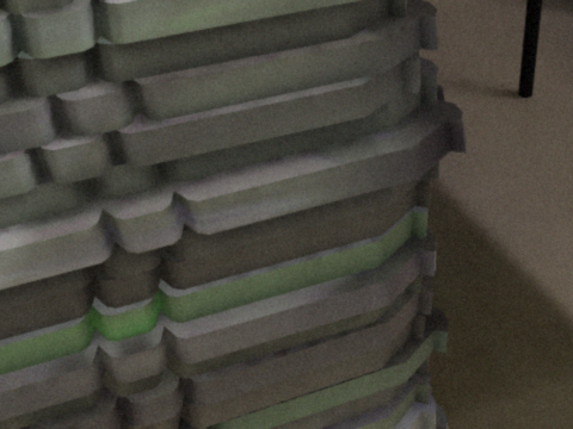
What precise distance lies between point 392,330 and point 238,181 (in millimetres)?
134

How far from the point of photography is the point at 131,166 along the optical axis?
14.08 inches

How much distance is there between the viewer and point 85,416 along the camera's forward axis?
39.7 centimetres

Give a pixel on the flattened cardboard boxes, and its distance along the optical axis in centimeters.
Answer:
[285, 114], 36.0 centimeters

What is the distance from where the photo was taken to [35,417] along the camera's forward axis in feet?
1.291

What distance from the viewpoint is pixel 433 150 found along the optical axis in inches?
15.64

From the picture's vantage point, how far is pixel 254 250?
391 millimetres

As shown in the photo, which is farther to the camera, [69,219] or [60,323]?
[60,323]

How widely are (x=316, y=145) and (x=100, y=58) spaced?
0.109 meters

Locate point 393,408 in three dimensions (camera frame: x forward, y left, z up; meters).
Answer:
(0.474, -0.063, -0.114)

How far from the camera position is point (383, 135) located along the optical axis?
39.4 centimetres

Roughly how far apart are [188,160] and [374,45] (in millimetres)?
99

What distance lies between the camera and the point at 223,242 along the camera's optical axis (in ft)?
1.253

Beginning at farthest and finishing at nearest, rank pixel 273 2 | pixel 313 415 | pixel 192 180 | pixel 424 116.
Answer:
1. pixel 313 415
2. pixel 424 116
3. pixel 192 180
4. pixel 273 2

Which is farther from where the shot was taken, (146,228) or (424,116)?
(424,116)

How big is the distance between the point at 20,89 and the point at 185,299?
123mm

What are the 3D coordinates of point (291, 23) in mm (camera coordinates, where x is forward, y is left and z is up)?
(353, -2, 84)

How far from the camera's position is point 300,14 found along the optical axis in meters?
0.352
